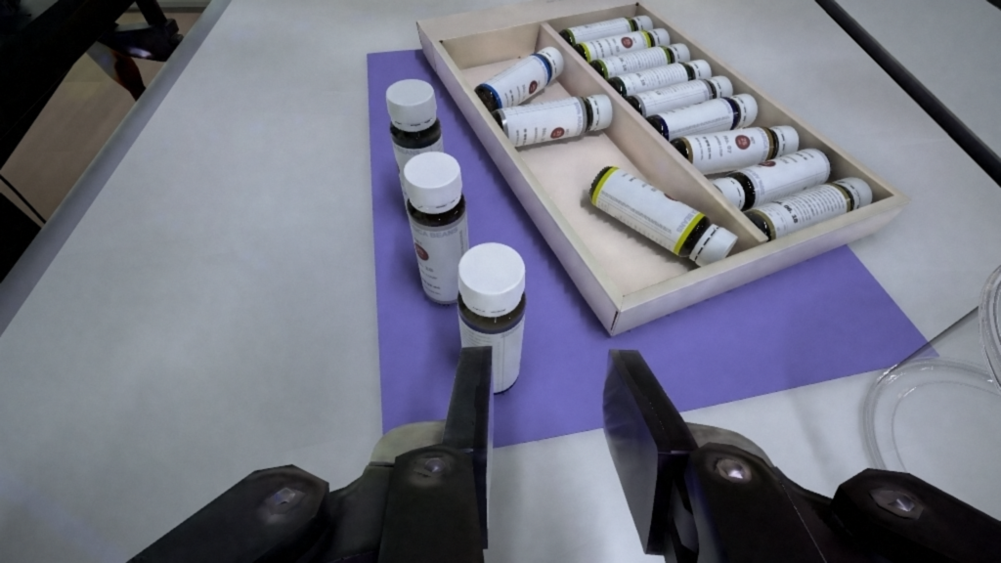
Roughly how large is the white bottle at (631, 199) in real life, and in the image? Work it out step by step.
Actual span ≈ 6.3 cm
Edges: (595, 178), (698, 239)
Span in pixels = √((698 − 595)² + (239 − 178)²) = 120 px
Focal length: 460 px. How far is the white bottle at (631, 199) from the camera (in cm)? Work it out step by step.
Distance = focal length × actual span ÷ span in pixels = 460 × 6.3 ÷ 120 = 24.1 cm
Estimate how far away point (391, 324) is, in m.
0.223
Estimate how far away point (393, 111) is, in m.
0.204
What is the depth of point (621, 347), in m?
0.218
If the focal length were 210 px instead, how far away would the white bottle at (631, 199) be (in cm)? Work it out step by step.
Distance = focal length × actual span ÷ span in pixels = 210 × 6.3 ÷ 120 = 11.0 cm
